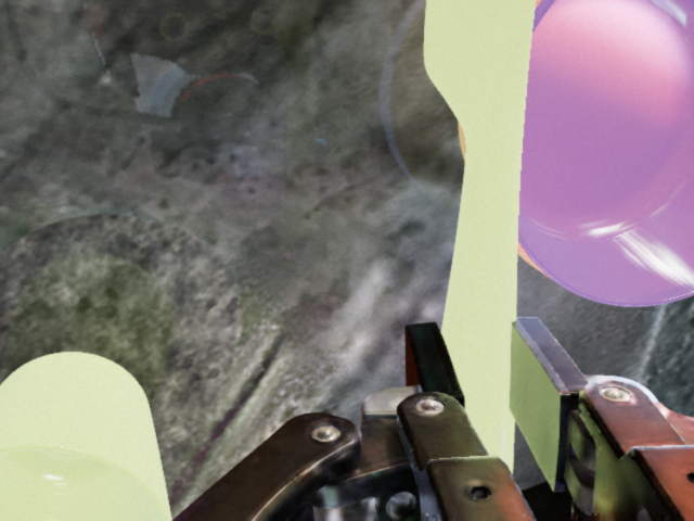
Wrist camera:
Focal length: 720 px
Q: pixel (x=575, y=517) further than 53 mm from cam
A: Yes.
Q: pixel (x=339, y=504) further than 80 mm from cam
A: Yes.
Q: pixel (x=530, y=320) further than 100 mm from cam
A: Yes.
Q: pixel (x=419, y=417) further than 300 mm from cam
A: No.
